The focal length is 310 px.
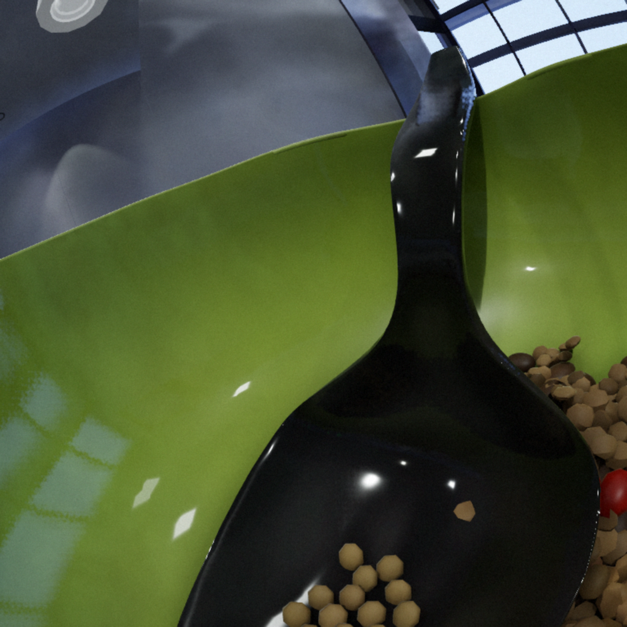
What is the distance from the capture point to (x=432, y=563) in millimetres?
34

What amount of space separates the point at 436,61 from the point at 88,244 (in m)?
0.15

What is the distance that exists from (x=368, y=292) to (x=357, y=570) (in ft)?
0.27

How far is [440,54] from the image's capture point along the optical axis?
101 mm

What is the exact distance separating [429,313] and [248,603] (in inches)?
2.21

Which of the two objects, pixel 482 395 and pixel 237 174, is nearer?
pixel 482 395

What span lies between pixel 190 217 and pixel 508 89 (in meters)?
0.11

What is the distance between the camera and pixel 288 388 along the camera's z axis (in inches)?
3.45

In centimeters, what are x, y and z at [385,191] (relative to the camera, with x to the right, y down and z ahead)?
(2.6, -4.3, 10.2)

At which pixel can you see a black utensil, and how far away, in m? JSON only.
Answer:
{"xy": [290, 542], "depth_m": 0.043}

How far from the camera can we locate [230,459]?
0.227ft

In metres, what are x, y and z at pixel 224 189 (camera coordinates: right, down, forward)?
(-0.030, -0.041, 0.094)

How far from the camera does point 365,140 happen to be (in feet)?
0.32

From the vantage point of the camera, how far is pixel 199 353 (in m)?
0.09

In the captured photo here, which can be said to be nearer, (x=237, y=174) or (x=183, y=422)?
(x=183, y=422)

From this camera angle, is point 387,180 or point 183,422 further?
point 387,180

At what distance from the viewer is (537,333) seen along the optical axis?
2.94 inches

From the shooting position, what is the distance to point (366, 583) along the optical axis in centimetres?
3.5
